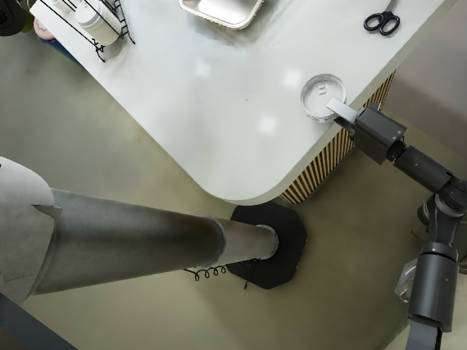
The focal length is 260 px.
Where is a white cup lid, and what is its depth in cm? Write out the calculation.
Location: (324, 88)
Endpoints: (306, 112), (339, 78)
Size in pixels = √((339 − 306)² + (112 − 78)²) = 47 px
Real size ≈ 9.3 cm
Depth = focal length × real size ÷ size in pixels = 260 × 9.3 ÷ 47 = 51.4 cm
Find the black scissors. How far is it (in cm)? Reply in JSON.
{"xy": [383, 17], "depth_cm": 61.0}
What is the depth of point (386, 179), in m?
1.535
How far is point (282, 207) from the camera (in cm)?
163.2
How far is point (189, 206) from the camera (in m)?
1.844
